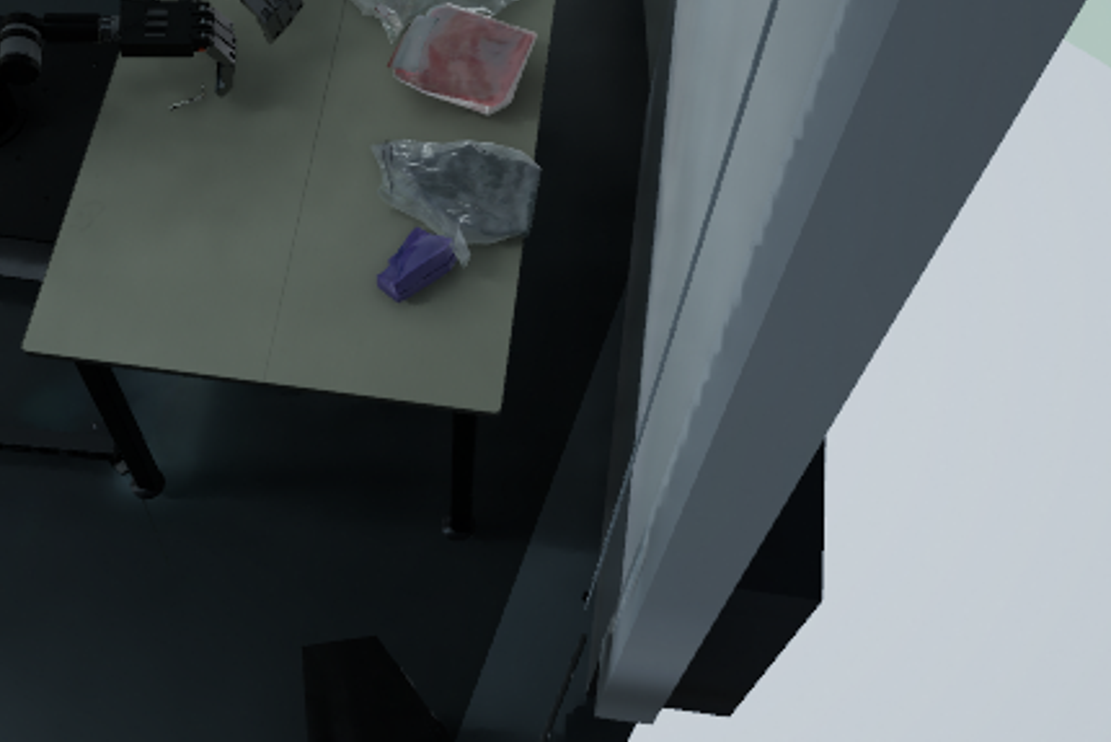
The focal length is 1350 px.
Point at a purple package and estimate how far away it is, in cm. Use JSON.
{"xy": [427, 259], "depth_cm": 227.0}
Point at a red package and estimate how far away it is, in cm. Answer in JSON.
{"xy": [453, 53], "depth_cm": 247.6}
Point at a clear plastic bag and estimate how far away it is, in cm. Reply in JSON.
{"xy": [487, 184], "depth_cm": 237.4}
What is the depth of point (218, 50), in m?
2.32
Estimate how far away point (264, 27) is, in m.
2.42
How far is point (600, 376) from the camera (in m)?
3.12
